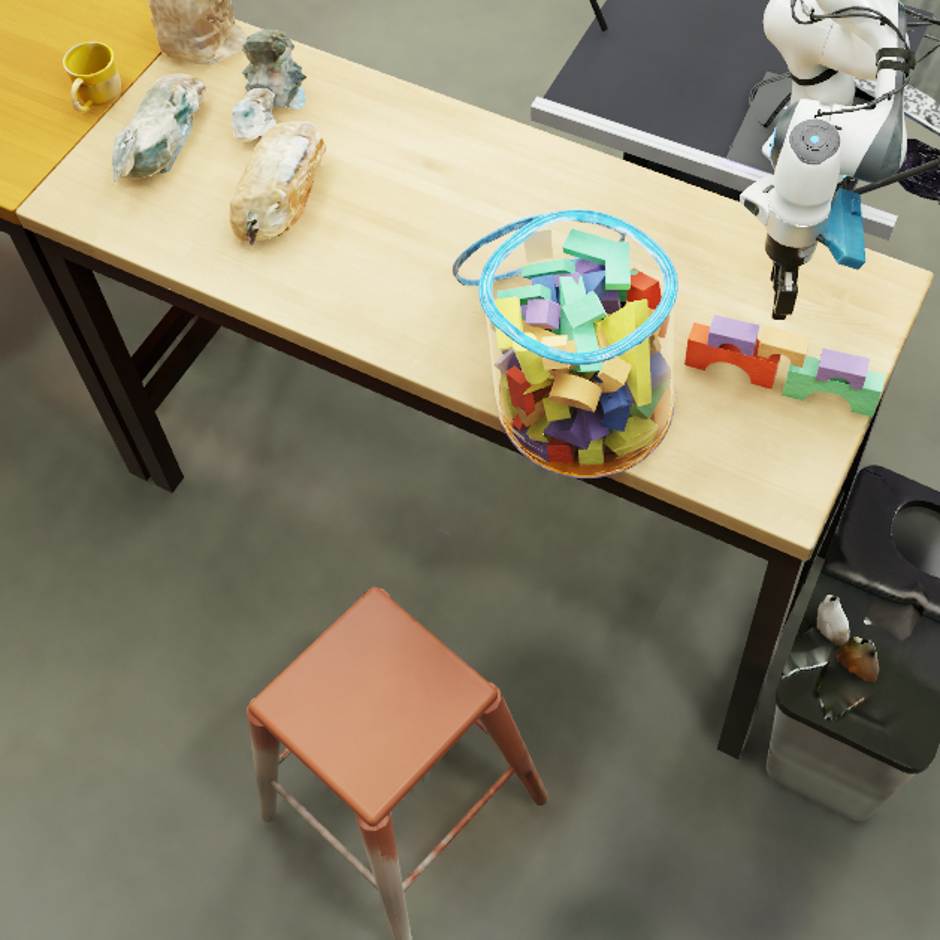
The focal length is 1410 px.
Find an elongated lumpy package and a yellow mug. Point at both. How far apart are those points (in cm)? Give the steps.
Elongated lumpy package: at (148, 147), depth: about 249.2 cm
Yellow mug: at (99, 73), depth: about 259.3 cm
Gap across the image: about 19.4 cm
Depth gap = 259.3 - 249.2 = 10.1 cm
Straight-line distance = sqrt(gap across the image^2 + depth gap^2) = sqrt(19.4^2 + 10.1^2) = 21.9 cm
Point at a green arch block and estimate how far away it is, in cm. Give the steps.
Pixel: (803, 387)
Edges: (787, 373), (880, 395)
Apparent size = sqrt((880 - 787)^2 + (395 - 373)^2) = 96 px
Physical size: about 14.8 cm
Depth = focal length * physical size / apparent size = 1410 * 14.8 / 96 = 217.4 cm
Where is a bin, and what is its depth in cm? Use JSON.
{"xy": [907, 670], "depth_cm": 253.9}
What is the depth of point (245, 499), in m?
3.33
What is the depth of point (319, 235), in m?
2.48
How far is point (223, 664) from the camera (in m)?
3.10
